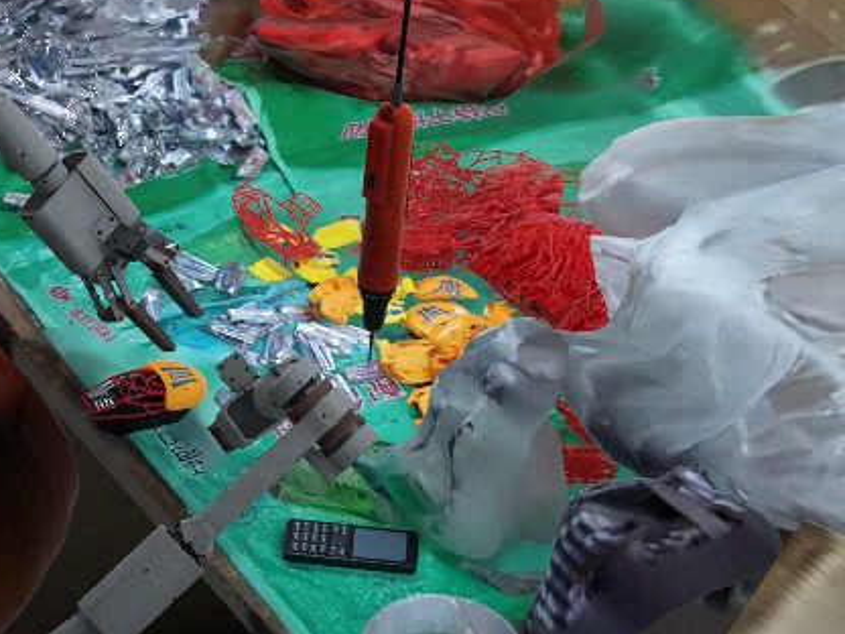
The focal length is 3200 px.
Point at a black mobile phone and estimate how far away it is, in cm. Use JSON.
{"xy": [362, 543], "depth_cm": 299.2}
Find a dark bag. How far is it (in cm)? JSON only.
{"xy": [716, 537], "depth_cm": 278.3}
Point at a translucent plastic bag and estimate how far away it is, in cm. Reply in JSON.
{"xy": [466, 500], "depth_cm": 295.9}
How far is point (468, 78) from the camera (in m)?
3.591
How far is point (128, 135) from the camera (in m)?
3.505
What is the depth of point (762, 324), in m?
2.868
